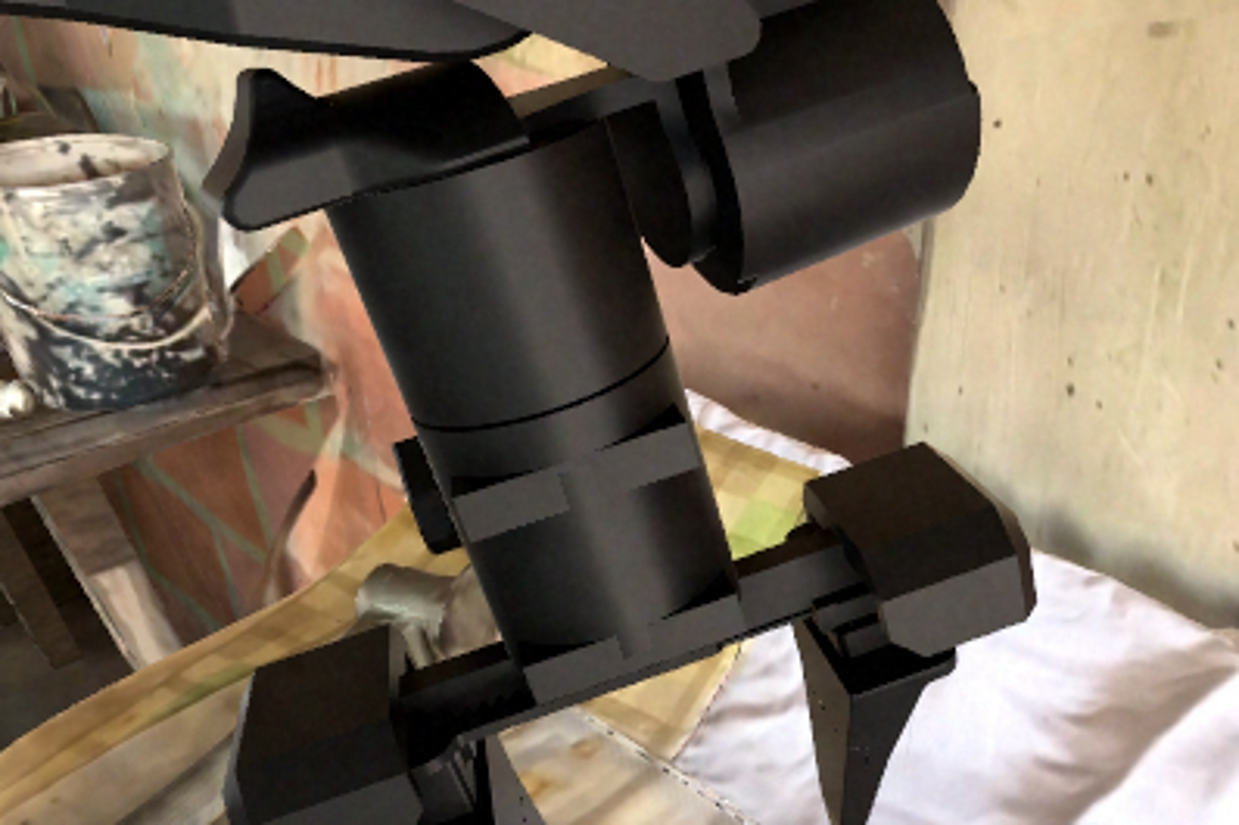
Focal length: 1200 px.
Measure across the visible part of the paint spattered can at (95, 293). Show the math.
True size ≈ 23.1 cm
Opposite edges: (61, 134), (120, 407)
Apparent size = sqrt((120 - 61)^2 + (407 - 134)^2) = 279 px
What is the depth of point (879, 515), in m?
0.28
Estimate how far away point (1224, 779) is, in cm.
40.4
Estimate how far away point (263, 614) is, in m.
0.56
